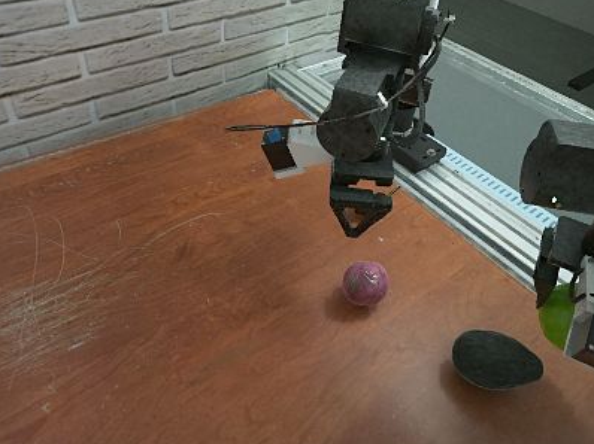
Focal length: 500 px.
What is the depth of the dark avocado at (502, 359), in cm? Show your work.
Actual span ≈ 8.8 cm
Edges: (452, 359), (540, 359)
Span in pixels = 540 − 452 = 88 px
Depth = focal length × actual span / span in pixels = 500 × 8.8 / 88 = 50.0 cm
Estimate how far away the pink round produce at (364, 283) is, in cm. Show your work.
Actual span ≈ 5.6 cm
Edges: (342, 281), (389, 286)
Span in pixels = √((389 − 342)² + (286 − 281)²) = 47 px
Depth = focal length × actual span / span in pixels = 500 × 5.6 / 47 = 59.6 cm
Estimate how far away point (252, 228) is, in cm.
70.4
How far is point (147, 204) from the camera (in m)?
0.726
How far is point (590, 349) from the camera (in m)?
0.379
